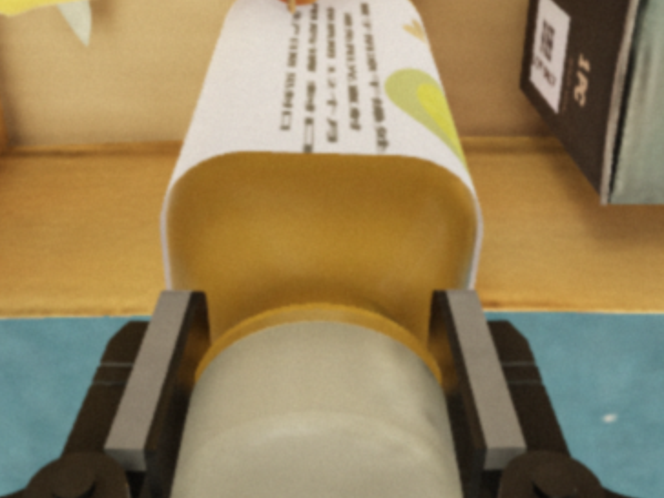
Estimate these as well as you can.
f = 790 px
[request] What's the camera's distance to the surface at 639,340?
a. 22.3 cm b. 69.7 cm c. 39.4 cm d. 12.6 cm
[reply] c
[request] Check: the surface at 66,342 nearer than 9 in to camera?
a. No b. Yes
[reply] a
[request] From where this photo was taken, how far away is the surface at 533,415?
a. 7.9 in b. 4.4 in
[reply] b
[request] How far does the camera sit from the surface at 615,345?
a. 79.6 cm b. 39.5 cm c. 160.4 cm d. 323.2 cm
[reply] b
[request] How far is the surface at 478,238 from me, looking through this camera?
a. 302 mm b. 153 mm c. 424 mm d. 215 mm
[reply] b
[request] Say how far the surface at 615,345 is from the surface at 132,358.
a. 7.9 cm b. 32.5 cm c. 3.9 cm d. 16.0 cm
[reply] b
